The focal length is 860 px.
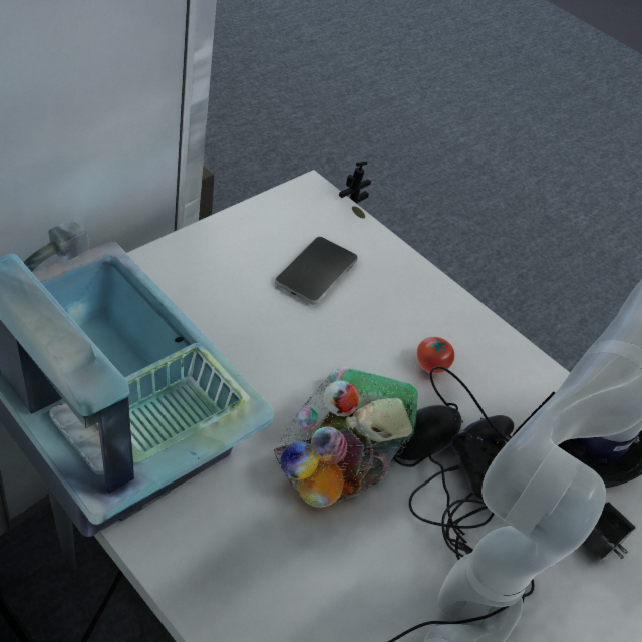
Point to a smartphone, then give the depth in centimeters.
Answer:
(305, 277), 148.5 centimeters

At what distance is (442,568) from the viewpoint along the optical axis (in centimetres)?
115.4

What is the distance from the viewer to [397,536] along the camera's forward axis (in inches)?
46.37

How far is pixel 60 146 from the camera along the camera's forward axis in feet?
4.214

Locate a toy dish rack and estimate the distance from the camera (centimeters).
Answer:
(219, 369), 119.1 centimeters

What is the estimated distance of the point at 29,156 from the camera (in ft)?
4.100

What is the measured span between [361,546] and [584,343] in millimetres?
1572

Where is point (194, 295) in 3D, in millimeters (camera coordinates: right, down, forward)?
(-211, -43, 1434)

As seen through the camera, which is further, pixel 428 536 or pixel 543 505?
pixel 428 536

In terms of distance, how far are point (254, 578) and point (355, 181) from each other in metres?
0.823

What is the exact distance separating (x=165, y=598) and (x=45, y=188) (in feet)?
2.099

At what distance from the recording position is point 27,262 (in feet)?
3.507

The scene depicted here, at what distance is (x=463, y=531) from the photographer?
1198mm

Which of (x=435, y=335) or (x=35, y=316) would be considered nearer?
(x=35, y=316)

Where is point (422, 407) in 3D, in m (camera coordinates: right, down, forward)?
(0.158, 0.135, 1.338)

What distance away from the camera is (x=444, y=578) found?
114.5 centimetres

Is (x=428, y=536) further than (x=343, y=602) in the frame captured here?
Yes

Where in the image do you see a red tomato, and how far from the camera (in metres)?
[427,352], 1.356 metres

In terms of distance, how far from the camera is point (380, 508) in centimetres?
120.4

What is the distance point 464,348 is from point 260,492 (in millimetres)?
447
